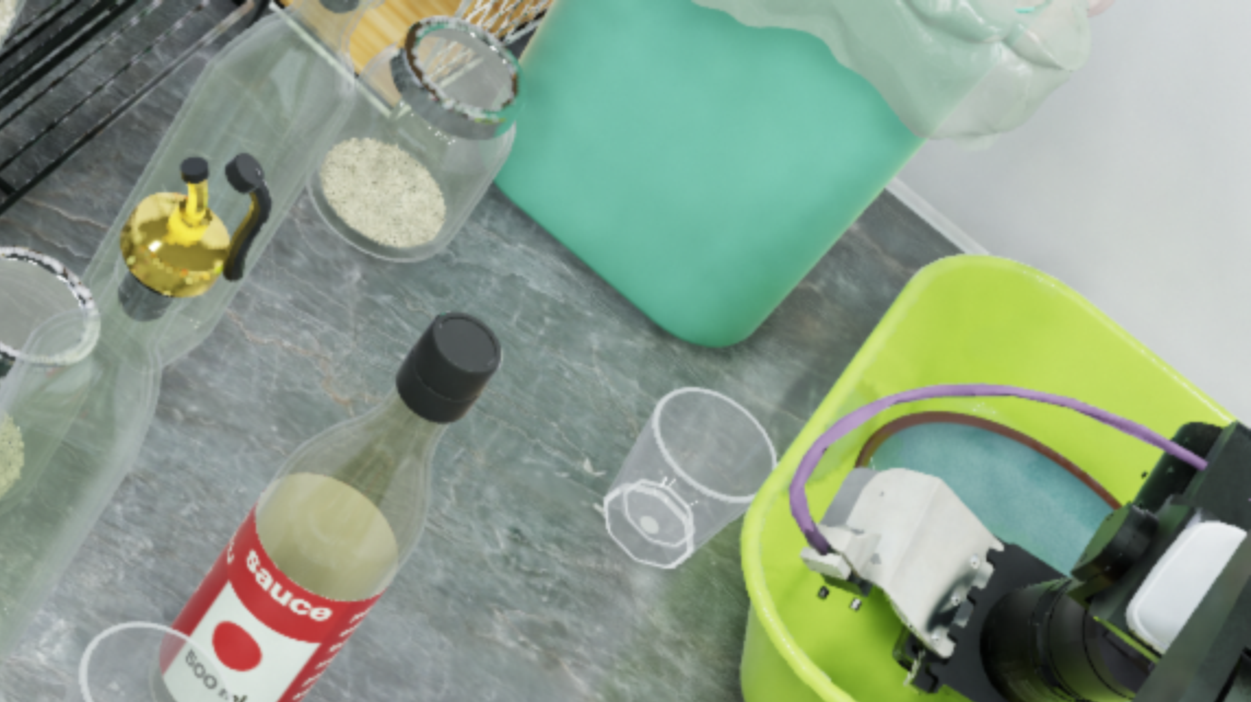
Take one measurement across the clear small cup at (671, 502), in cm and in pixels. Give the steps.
Actual size ≈ 8.8 cm
Opposite edges: (634, 558), (737, 404)
Size in the image = √((737 - 634)² + (558 - 404)²) = 185 px
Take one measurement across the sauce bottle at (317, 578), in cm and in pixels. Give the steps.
Actual size ≈ 6.2 cm
Opposite edges: (242, 522), (365, 614)
Size in the image = √((365 - 242)² + (614 - 522)²) = 154 px
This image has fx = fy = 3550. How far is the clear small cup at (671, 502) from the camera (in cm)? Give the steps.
Depth = focal length × actual size / size in the image = 3550 × 8.8 / 185 = 168.9 cm
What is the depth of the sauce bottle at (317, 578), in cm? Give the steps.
Depth = focal length × actual size / size in the image = 3550 × 6.2 / 154 = 142.9 cm
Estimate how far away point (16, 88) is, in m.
1.468
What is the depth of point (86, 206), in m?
1.651
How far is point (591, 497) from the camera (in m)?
1.695
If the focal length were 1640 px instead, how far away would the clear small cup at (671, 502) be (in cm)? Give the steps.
Depth = focal length × actual size / size in the image = 1640 × 8.8 / 185 = 78.0 cm
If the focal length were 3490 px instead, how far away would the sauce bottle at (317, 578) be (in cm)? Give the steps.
Depth = focal length × actual size / size in the image = 3490 × 6.2 / 154 = 140.5 cm
